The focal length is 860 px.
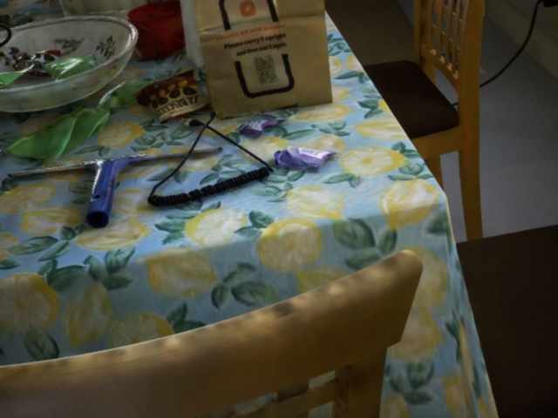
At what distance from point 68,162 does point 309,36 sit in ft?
1.271

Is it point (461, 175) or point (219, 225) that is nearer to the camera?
point (219, 225)

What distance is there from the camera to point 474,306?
126.9cm

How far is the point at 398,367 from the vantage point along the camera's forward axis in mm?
1068

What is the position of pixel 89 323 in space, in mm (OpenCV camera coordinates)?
(-224, 136, 1018)

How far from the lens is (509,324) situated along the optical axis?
122.6 cm

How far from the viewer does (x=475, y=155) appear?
1.906m

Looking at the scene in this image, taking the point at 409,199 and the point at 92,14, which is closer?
the point at 409,199

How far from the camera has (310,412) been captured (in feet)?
3.622

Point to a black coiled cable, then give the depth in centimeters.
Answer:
[161, 200], 107.1 centimeters

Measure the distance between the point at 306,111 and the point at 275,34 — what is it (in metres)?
0.126

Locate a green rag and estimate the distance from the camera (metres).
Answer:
(39, 140), 1.275 metres

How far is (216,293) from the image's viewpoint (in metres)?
1.027

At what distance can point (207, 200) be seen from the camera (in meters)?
1.082

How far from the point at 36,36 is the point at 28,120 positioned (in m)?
0.266

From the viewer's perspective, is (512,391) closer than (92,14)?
Yes

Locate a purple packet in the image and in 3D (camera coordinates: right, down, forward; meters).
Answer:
(299,153), at (0.027, -0.072, 1.127)

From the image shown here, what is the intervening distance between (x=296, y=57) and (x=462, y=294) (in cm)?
42.2

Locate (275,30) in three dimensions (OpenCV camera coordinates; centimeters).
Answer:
(-0.6, -25.1, 120.9)

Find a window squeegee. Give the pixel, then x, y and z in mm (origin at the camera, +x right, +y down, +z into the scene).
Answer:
(102,193), at (-220, -19, 1072)

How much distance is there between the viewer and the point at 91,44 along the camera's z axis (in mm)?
1552
